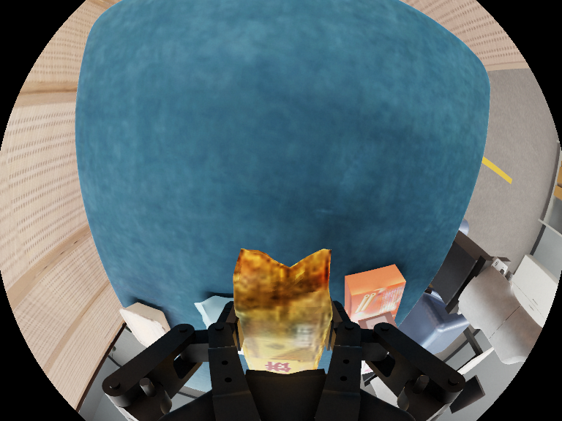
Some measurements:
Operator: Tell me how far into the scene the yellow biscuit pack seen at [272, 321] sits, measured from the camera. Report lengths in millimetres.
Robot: about 95 mm
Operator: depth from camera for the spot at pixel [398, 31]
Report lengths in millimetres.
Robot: about 144 mm
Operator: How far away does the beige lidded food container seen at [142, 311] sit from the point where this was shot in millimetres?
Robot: about 320 mm
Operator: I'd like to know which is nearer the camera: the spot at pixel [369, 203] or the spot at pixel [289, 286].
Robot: the spot at pixel [289, 286]
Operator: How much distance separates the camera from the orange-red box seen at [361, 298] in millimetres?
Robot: about 250 mm
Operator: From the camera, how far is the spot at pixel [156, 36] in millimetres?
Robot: about 151 mm
